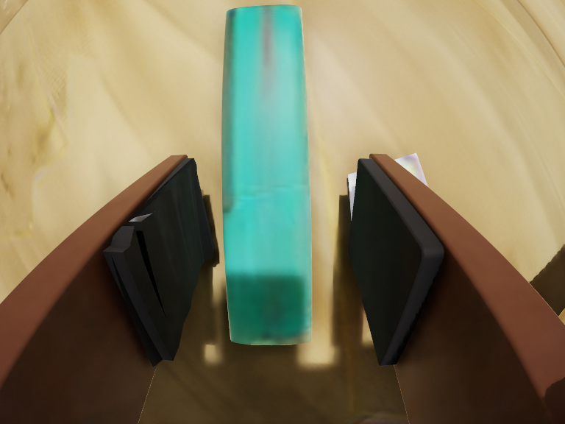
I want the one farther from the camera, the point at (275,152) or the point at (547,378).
the point at (275,152)

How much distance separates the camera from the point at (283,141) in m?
0.067 metres

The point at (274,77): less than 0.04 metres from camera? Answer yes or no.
no

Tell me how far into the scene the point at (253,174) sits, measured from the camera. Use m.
0.067 metres

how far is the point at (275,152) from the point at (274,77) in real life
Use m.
0.020 metres

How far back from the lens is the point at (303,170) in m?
0.068 metres

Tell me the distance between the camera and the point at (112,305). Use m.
0.031 metres

